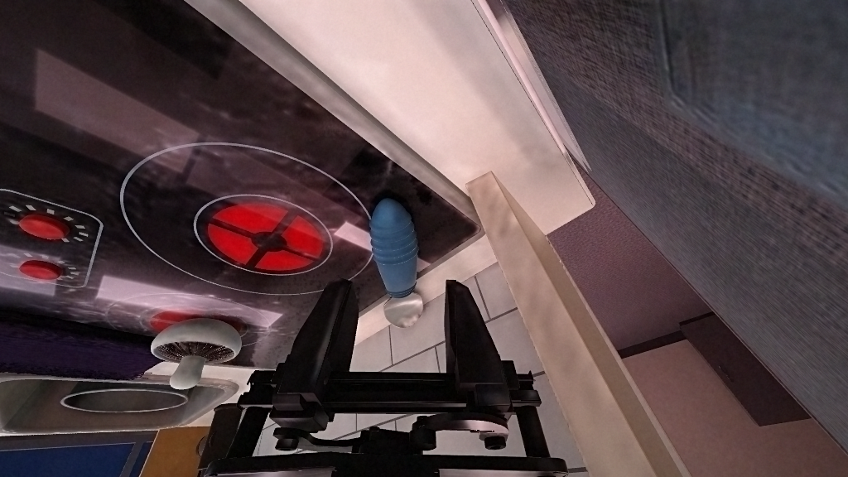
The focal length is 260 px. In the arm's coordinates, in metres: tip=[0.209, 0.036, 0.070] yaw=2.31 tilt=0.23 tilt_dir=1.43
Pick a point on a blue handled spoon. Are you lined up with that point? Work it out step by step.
Blue handled spoon: at (389, 243)
Spot straight below the gripper: (398, 264)
Error right in the picture ≈ -0.003 m
Error up in the picture ≈ 0.016 m
Picture right, in the arm's axes = (cos(yaw), sin(yaw)) = (cos(2.31), sin(2.31)) = (-0.674, 0.739)
Picture up, in the arm's axes = (-sin(yaw), cos(yaw)) = (-0.739, -0.674)
Move = error right × picture right + error up × picture up = -0.003 × (-0.674, 0.739) + 0.016 × (-0.739, -0.674) = (-0.010, -0.013) m
New position = tip + move = (0.209, 0.036) + (-0.010, -0.013) = (0.199, 0.023) m
Length of the move = √((-0.010)² + (-0.013)²) = 0.016 m
Lined up (within 0.02 m)? 0.016 < 0.02, so yes
